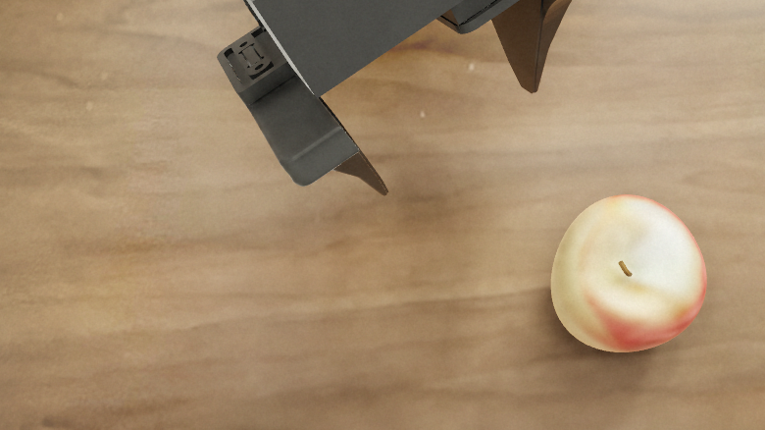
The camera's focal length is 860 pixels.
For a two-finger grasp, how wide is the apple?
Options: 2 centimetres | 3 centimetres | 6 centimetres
6 centimetres
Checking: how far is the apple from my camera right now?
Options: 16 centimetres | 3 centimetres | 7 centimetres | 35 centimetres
35 centimetres
